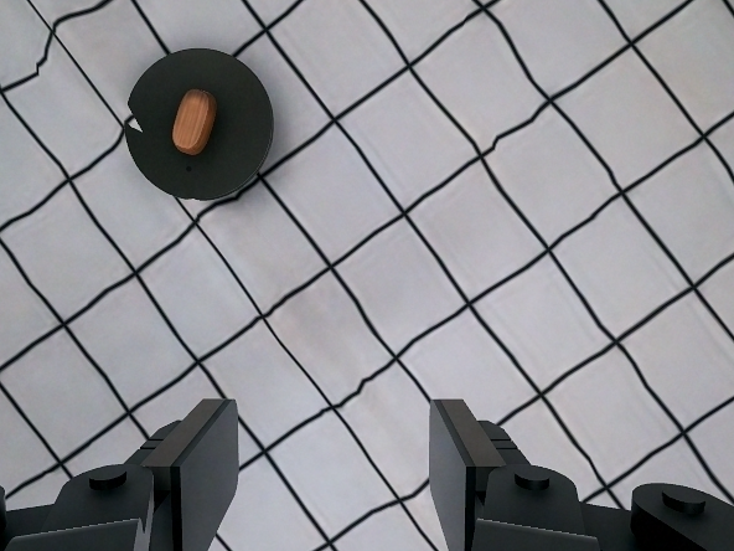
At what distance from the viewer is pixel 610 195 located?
220 mm

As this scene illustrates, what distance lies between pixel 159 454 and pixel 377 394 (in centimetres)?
14.2

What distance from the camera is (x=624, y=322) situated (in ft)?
0.727

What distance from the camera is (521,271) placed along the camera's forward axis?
222mm

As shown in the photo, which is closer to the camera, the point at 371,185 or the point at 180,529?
the point at 180,529

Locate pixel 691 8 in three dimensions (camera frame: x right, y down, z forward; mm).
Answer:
(131, -108, 218)

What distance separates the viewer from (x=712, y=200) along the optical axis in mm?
219

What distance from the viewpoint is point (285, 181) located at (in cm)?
22.3

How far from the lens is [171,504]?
0.084 metres

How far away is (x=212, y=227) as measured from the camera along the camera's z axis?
21.3cm

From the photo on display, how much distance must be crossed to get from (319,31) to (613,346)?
178 millimetres

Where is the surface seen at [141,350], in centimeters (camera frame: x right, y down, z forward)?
(-9.7, 3.2, 22.7)

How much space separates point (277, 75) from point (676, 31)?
163mm

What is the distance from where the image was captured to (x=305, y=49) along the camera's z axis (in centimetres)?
22.1

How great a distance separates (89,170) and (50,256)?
0.133 feet

